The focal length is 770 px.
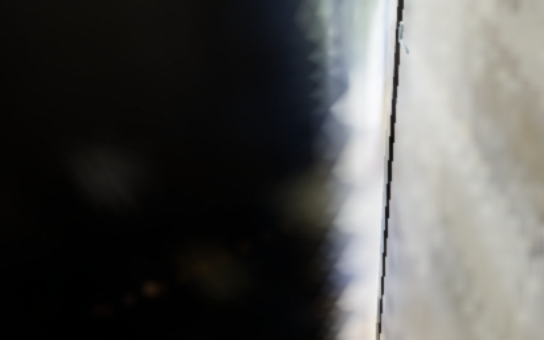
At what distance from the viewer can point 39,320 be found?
103.0cm

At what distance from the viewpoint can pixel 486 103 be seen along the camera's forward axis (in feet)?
1.96

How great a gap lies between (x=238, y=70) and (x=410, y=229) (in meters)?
0.29

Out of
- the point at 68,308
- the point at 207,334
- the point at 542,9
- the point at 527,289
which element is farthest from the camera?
the point at 207,334

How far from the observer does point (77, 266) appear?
0.96m

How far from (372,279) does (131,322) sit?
364 millimetres

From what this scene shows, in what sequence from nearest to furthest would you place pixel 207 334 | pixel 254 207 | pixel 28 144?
1. pixel 28 144
2. pixel 254 207
3. pixel 207 334

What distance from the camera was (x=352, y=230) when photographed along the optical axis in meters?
1.05

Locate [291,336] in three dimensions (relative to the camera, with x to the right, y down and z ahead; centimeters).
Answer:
(3.2, 27.1, 123.5)

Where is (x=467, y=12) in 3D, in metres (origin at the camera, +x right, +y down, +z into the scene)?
(0.152, -0.122, 0.595)

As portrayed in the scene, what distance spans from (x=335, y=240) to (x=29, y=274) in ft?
1.32

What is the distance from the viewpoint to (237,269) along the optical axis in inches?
41.44

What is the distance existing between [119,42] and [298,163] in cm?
28.1

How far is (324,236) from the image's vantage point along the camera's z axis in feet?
3.42

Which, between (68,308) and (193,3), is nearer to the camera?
(193,3)

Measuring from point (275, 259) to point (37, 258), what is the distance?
1.035 ft

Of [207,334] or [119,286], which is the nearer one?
[119,286]

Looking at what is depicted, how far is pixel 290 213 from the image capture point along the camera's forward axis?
3.238 feet

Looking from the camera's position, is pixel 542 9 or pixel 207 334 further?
pixel 207 334

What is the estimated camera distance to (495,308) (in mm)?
682

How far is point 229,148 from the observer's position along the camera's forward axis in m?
0.87

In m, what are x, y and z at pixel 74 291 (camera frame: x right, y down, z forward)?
(-0.257, 0.159, 1.000)

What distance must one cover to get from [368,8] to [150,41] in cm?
21.7
